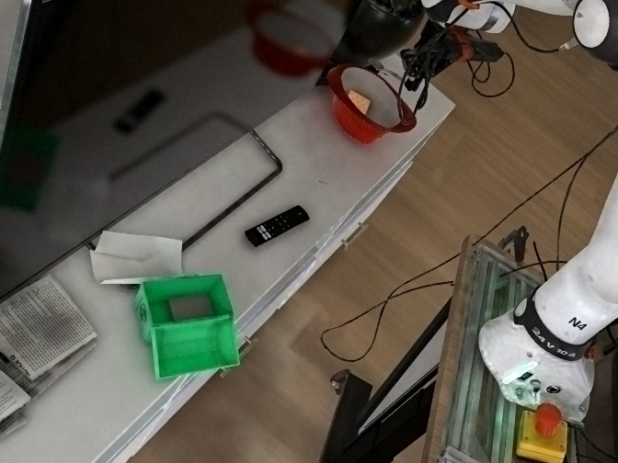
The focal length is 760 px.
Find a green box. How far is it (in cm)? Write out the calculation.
Location: (200, 336)
Edges: (177, 277), (195, 372)
Apparent span = sqrt((195 - 177)^2 + (372 - 277)^2) = 97 px
Physical span ≈ 15.3 cm
Distance = focal length * physical span / apparent span = 760 * 15.3 / 97 = 119.9 cm
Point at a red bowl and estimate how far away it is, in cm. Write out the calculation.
Location: (383, 102)
Edges: (335, 67), (386, 133)
Apparent span = sqrt((386 - 335)^2 + (133 - 67)^2) = 83 px
Physical span ≈ 20.1 cm
Distance = focal length * physical span / apparent span = 760 * 20.1 / 83 = 184.0 cm
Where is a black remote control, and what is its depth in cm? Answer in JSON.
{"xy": [259, 237], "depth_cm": 141.6}
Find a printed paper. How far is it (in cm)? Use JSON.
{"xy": [13, 372], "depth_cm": 105.1}
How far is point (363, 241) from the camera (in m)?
2.443
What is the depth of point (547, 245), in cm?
289.4
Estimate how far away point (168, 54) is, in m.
0.993
